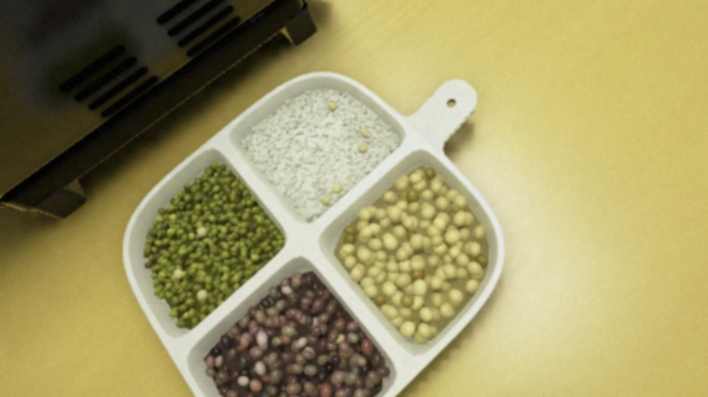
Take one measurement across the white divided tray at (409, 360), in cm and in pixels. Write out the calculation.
Actual size ≈ 16.5 cm
Opposite edges: (232, 121), (430, 362)
Size in the image = √((430 - 232)² + (362 - 121)²) = 312 px
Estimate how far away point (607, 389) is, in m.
0.21
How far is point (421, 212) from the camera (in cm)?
24.4
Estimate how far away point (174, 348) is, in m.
0.23
